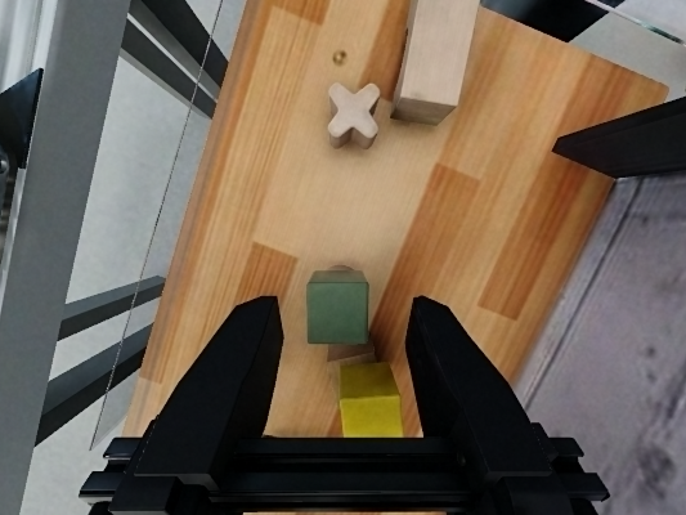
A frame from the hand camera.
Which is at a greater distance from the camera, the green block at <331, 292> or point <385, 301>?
Point <385, 301> is the more distant one.
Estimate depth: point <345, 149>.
Around 16 centimetres.
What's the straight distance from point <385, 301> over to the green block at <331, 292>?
Straight line: 7 centimetres.
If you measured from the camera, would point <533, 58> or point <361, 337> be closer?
Going with point <361, 337>.
